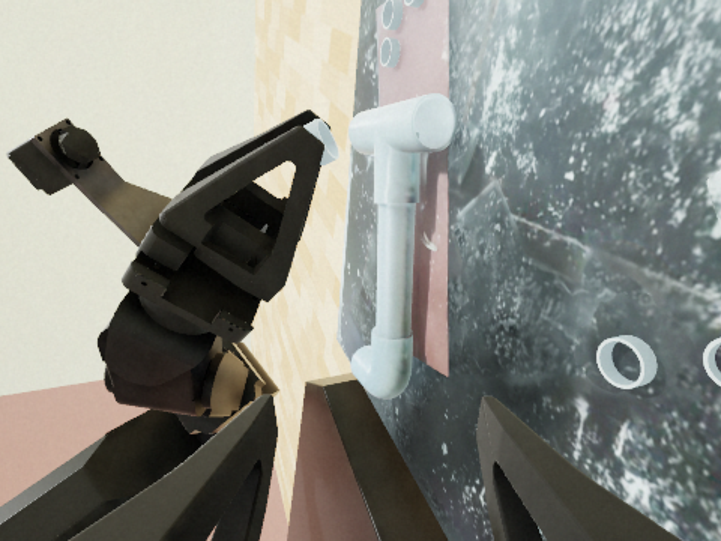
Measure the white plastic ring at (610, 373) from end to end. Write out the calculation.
True span ≈ 2.0 cm
Edges: (620, 336), (633, 387)
Apparent span = √((633 − 620)² + (387 − 336)²) = 53 px
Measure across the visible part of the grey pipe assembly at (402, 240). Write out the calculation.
True span ≈ 21.4 cm
Edges: (402, 101), (402, 392)
Apparent span = 392 − 101 = 291 px
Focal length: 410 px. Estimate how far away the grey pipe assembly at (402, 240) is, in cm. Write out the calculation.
Depth = focal length × true span / apparent span = 410 × 21.4 / 291 = 30.2 cm
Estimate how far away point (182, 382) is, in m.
0.28
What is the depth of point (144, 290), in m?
0.19
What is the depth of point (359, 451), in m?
0.42
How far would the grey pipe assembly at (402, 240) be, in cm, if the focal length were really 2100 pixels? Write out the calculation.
Depth = focal length × true span / apparent span = 2100 × 21.4 / 291 = 154.4 cm
